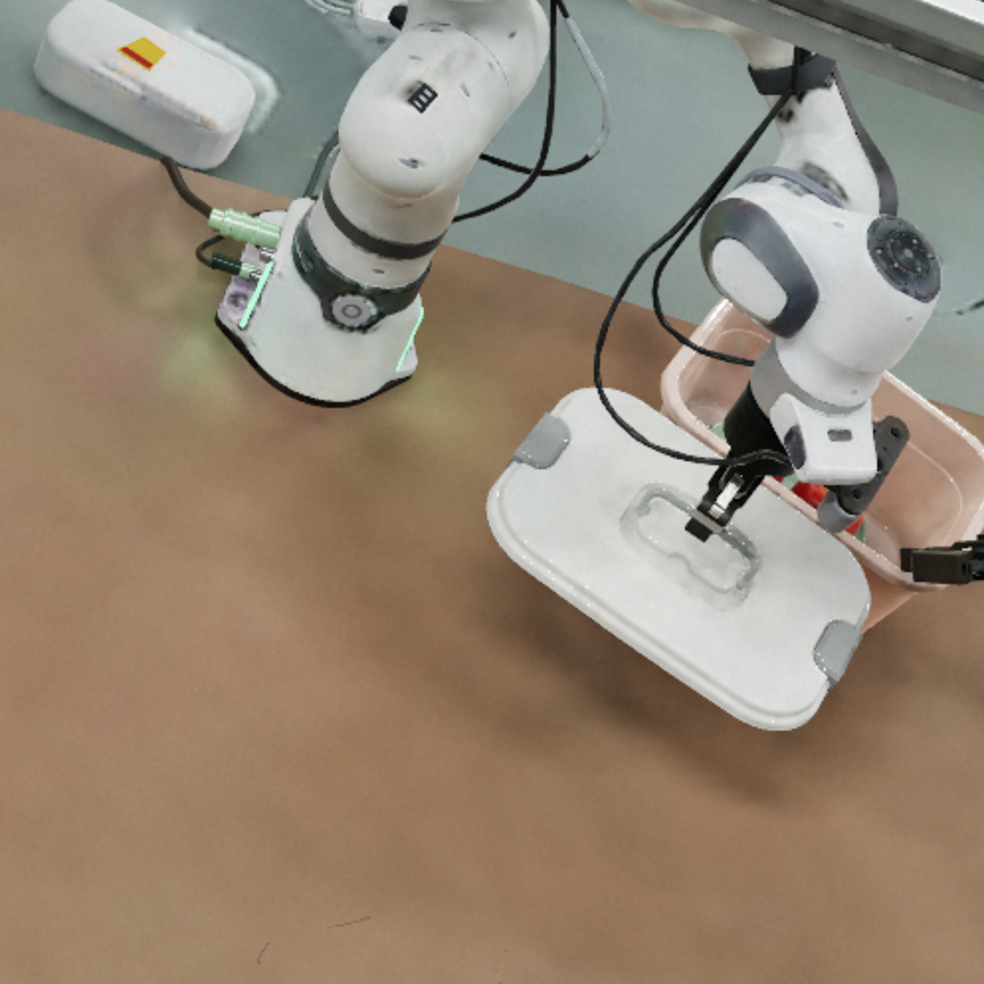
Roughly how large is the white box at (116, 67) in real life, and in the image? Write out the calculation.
Physical span ≈ 28.8 cm
Opposite edges: (45, 30), (241, 133)
Apparent span = √((241 - 45)² + (133 - 30)²) = 221 px
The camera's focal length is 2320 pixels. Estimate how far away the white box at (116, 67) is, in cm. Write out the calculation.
Distance = focal length · physical span / apparent span = 2320 · 28.8 / 221 = 302.3 cm
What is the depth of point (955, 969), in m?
2.057
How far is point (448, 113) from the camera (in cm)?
182.3
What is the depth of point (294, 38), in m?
3.491
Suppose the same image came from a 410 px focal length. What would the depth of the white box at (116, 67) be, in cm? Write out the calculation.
Distance = focal length · physical span / apparent span = 410 · 28.8 / 221 = 53.4 cm
